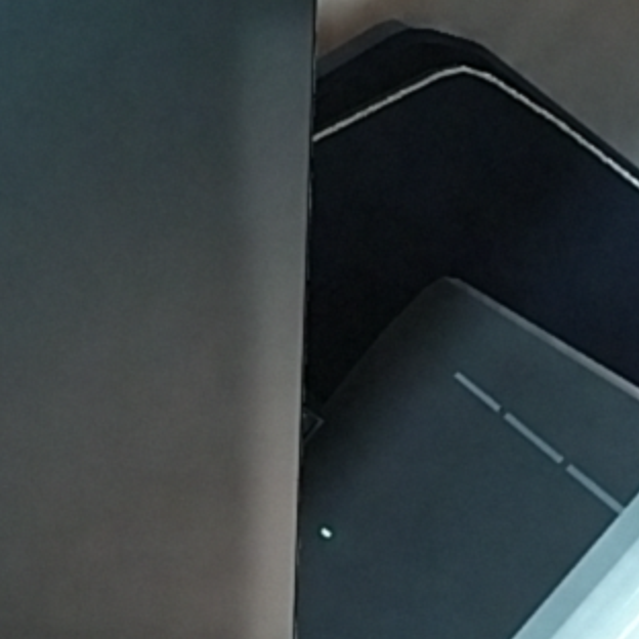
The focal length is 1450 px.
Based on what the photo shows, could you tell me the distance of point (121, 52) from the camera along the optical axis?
100mm

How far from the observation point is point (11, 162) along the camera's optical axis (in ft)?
0.325

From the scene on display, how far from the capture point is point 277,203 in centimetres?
10.1

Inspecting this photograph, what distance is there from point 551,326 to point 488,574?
32.6cm

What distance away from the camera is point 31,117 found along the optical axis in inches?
3.90

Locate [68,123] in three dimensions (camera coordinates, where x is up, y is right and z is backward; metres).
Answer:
(0.014, -0.017, -0.099)

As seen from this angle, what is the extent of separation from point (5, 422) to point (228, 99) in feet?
0.090

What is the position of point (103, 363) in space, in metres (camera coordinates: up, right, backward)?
(-0.003, -0.015, -0.100)

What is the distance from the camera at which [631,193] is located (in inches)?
35.60

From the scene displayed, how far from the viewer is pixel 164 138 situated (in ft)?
0.329

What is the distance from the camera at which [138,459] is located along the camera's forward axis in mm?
101

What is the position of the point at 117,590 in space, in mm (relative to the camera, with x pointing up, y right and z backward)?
(-19, -14, -101)

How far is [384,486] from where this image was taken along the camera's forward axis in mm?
765

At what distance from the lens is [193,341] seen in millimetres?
101
